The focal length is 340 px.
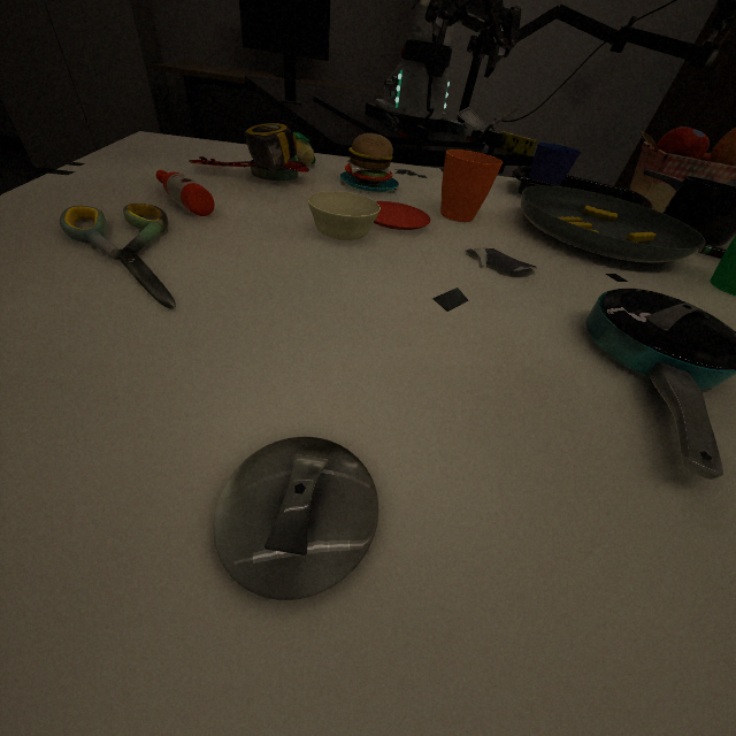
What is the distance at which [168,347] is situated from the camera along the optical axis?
230mm

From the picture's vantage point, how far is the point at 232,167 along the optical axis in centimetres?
55.7

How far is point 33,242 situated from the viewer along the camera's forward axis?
1.009 feet

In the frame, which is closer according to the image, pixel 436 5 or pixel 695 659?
pixel 695 659

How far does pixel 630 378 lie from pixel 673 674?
0.199 meters

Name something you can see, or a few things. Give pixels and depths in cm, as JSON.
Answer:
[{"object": "red white bottle", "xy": [191, 201], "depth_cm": 37.9}, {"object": "toy burger", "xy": [370, 147], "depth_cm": 52.0}, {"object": "grey round plate", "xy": [545, 217], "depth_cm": 46.0}, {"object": "grey lid", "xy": [306, 514], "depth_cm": 14.2}, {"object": "scissors", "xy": [123, 254], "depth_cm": 30.0}]

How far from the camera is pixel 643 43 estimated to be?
851mm

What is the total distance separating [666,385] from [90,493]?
34.5 cm

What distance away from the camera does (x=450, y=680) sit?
123 mm

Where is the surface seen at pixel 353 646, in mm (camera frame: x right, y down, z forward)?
(-5, 104, 127)

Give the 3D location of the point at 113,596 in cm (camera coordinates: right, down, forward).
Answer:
(-9.7, 8.7, 12.9)

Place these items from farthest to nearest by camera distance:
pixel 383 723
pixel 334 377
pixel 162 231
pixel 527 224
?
1. pixel 527 224
2. pixel 162 231
3. pixel 334 377
4. pixel 383 723

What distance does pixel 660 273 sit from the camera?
0.452 meters

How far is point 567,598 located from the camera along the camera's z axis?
148mm

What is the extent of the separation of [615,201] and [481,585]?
2.265 feet

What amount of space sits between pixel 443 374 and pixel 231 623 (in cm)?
18.4

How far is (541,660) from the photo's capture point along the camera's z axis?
0.429ft

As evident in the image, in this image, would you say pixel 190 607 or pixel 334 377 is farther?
pixel 334 377
